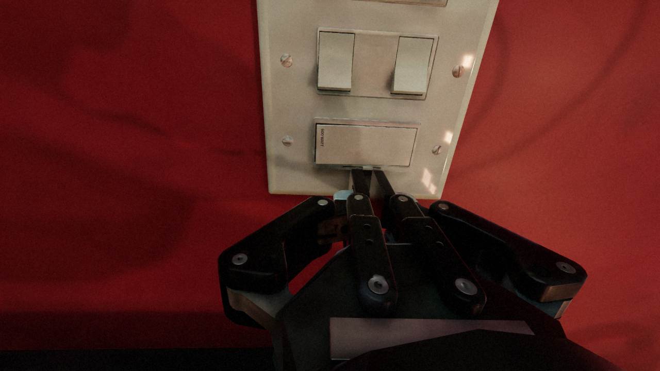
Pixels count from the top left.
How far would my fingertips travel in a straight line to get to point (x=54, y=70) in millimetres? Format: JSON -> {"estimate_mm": 190}
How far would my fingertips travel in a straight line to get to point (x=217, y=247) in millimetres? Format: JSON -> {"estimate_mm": 129}
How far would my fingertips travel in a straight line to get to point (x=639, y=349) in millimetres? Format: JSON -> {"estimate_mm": 411}
